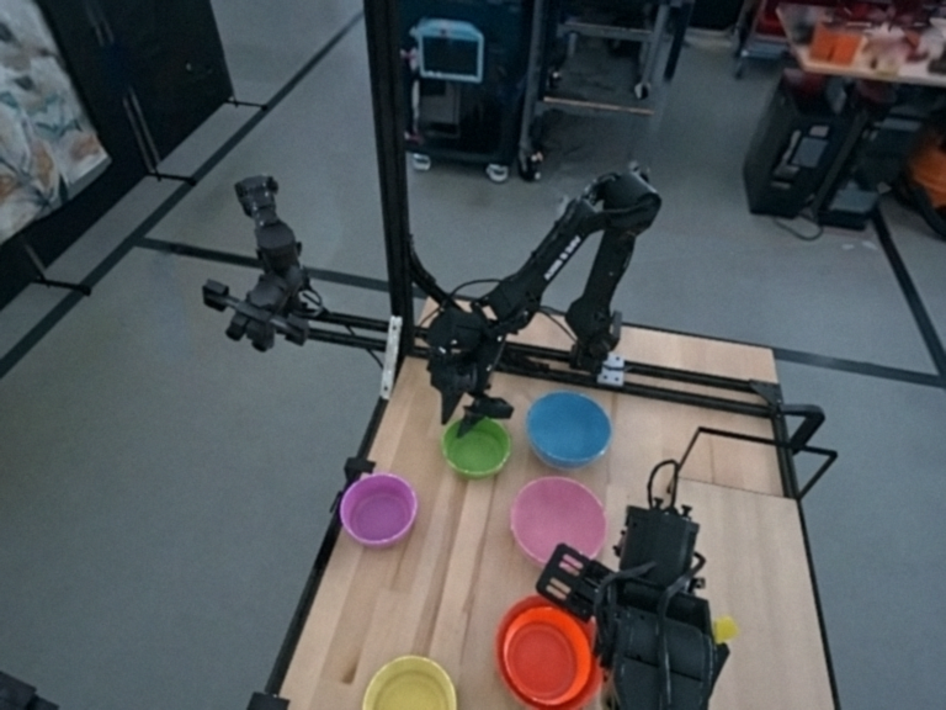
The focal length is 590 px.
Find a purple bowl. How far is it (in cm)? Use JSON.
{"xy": [389, 508], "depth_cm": 97.2}
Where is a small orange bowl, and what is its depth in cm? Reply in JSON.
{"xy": [546, 667], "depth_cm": 81.3}
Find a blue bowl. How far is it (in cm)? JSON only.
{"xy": [559, 420], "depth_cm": 108.7}
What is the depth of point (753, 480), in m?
1.035
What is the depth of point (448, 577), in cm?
90.2
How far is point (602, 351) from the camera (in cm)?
107.8
